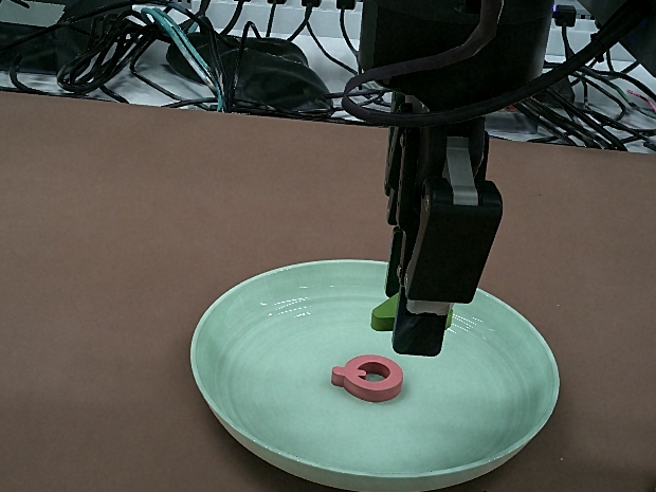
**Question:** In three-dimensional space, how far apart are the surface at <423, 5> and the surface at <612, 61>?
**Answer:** 0.884 meters

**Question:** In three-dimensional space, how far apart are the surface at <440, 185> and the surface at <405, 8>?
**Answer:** 0.067 meters

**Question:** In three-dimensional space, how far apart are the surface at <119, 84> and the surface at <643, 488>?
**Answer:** 0.713 meters

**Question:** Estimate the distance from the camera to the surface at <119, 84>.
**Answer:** 0.992 meters

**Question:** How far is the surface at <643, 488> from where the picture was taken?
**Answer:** 0.468 meters

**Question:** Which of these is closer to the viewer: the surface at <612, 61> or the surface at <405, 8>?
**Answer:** the surface at <405, 8>

